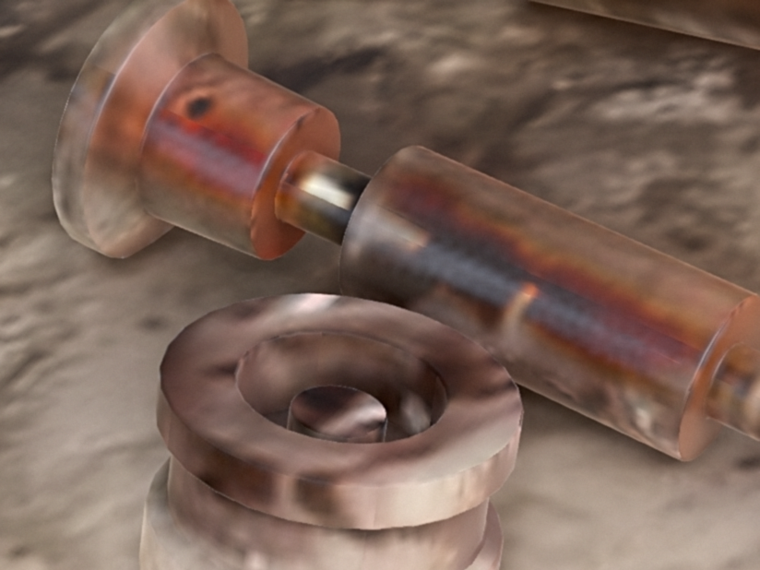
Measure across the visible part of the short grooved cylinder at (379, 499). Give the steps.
True size ≈ 9.9 cm
Edges: (162, 465), (498, 518)
Size in the image = √((498 − 162)² + (518 − 465)²) = 340 px
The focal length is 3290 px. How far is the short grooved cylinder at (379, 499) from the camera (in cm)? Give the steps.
Distance from the camera = focal length × true size ÷ size in the image = 3290 × 9.9 ÷ 340 = 95.8 cm
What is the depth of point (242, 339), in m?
0.93
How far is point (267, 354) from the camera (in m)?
0.93
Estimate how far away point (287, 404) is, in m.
0.95
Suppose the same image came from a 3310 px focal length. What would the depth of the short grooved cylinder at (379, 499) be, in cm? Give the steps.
Distance from the camera = focal length × true size ÷ size in the image = 3310 × 9.9 ÷ 340 = 96.4 cm
